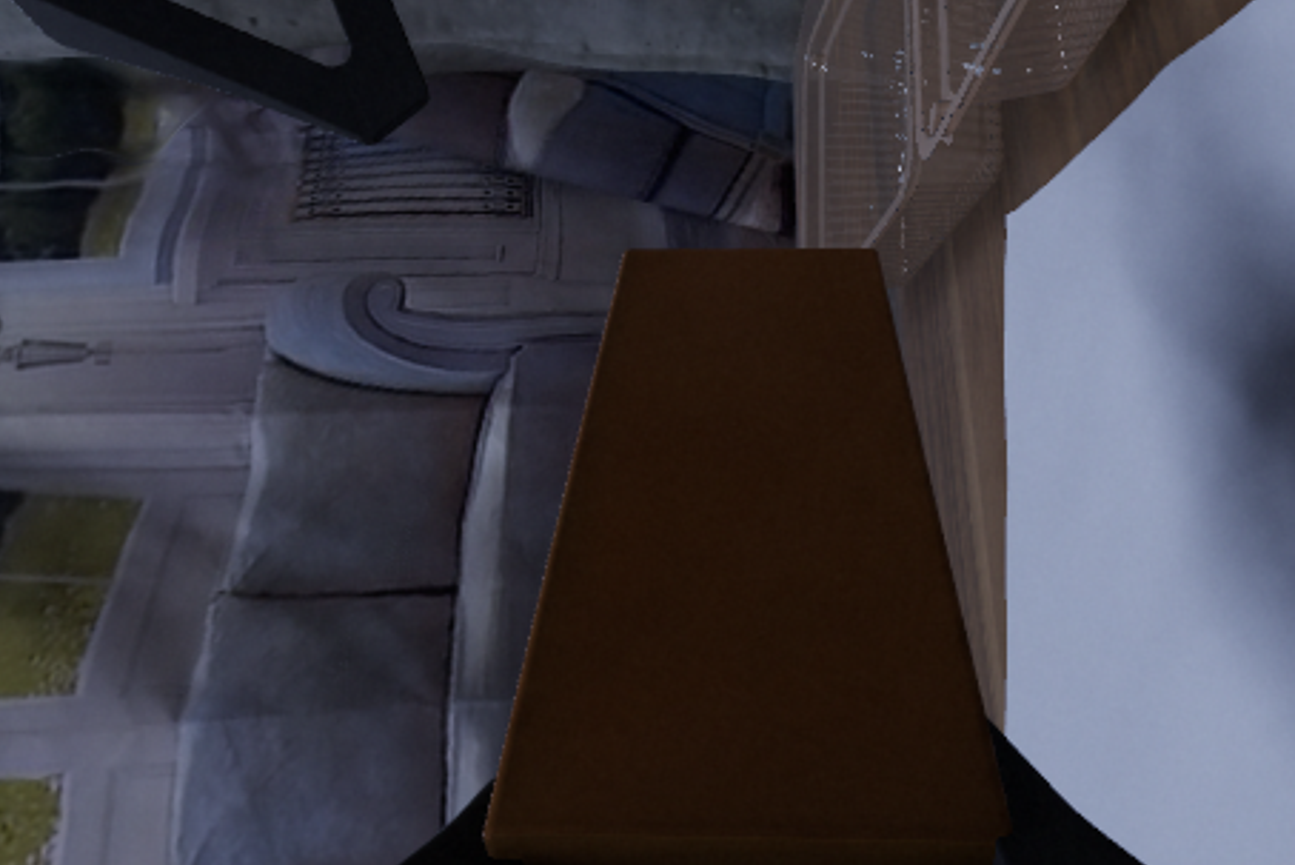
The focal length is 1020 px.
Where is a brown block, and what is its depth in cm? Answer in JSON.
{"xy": [808, 840], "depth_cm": 7.2}
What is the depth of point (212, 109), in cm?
88.9
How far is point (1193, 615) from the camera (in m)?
0.210
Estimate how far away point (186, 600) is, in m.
0.651
